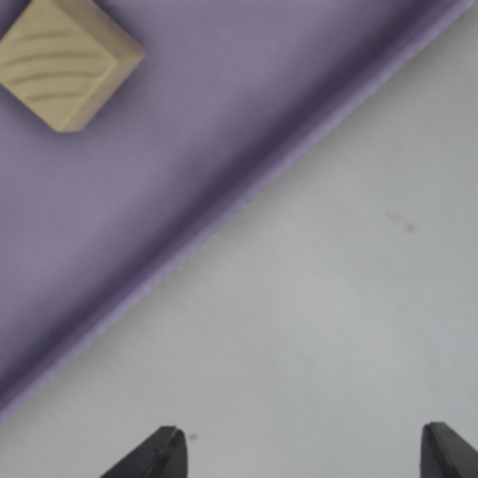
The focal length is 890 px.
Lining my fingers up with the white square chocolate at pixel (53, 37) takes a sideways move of two inches to the left.
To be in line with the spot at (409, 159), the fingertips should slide one inch to the right.
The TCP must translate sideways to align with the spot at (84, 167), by two inches to the left.
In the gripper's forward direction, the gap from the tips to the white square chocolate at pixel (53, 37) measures three inches.
